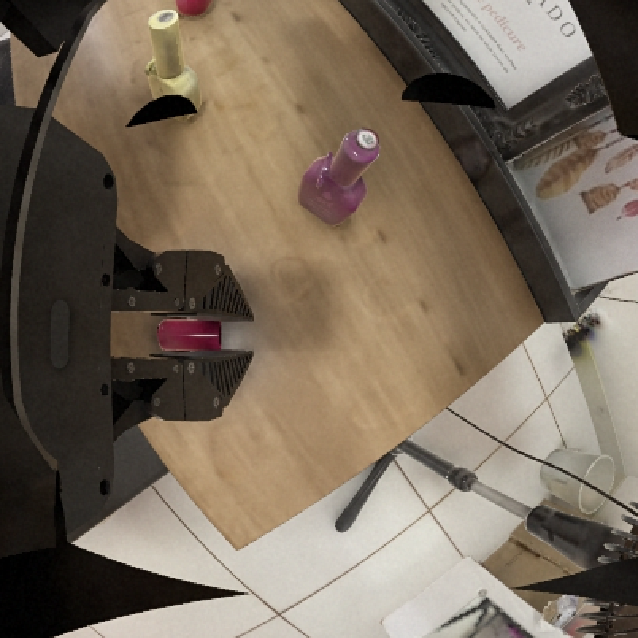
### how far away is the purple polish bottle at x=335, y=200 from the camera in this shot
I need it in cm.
19.3

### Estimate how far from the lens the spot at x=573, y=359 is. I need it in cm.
119.9

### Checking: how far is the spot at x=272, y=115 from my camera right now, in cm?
22.6

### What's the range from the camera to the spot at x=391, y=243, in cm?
24.0

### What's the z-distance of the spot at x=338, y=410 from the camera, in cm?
22.8

